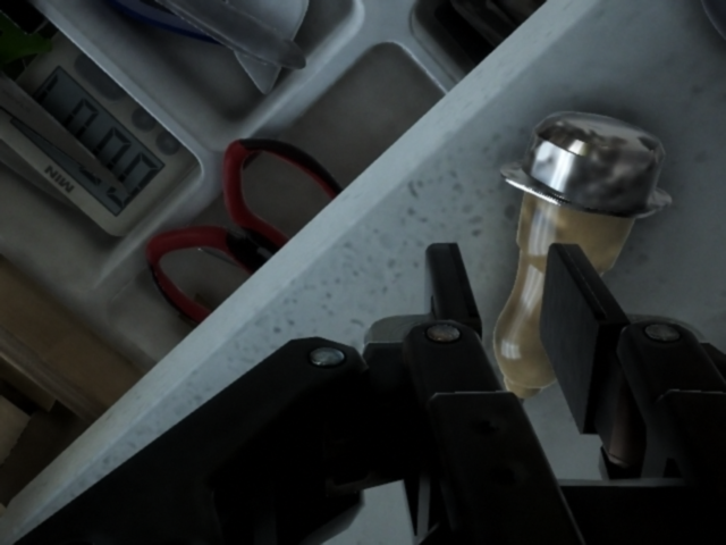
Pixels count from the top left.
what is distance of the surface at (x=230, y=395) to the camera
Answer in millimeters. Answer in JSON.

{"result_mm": 113}

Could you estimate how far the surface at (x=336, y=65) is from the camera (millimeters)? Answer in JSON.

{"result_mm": 340}

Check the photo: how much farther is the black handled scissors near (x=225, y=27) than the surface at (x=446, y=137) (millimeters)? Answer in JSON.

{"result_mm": 96}

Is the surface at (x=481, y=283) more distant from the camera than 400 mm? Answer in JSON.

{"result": false}

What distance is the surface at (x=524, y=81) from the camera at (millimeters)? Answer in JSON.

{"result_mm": 232}

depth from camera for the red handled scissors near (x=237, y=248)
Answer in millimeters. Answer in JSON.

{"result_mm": 361}

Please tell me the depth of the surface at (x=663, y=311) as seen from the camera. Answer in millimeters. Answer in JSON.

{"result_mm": 261}

